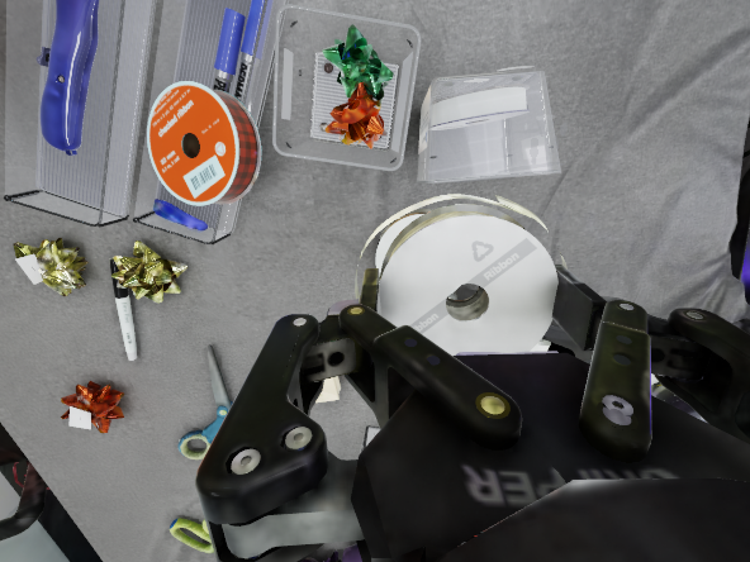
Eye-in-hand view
<question>Could you tell me how far to the left or right the orange bow at <351, 113> is from the fingers, in millimetres?</question>
<answer>left by 67mm</answer>
<question>gap between jaw tips and the gold gift bow at <160, 279>, in millimetres?</question>
<answer>324mm</answer>
<question>I'm aiming for the red ribbon spool at <197, 131>: left or right from here?</question>
<answer>left</answer>
<question>Please report the distance between the fingertips and the blue box cutter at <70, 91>. Give it in millimetres.</question>
<answer>325mm</answer>
